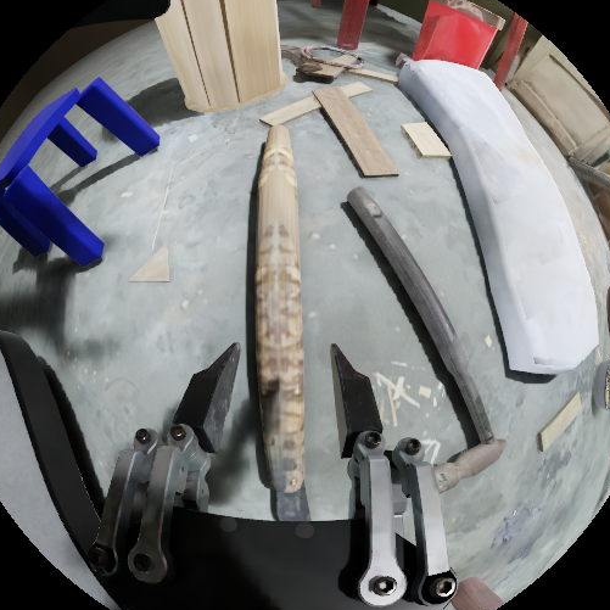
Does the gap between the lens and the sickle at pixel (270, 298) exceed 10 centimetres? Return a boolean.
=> True
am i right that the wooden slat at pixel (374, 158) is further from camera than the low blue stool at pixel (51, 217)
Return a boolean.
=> True
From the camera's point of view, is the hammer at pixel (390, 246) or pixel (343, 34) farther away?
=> Pixel (343, 34) is further.
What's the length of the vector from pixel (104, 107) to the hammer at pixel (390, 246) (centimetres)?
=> Approximately 38.5 centimetres.
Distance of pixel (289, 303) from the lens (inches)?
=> 7.8 inches.
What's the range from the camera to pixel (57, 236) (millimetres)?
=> The depth is 173 millimetres.
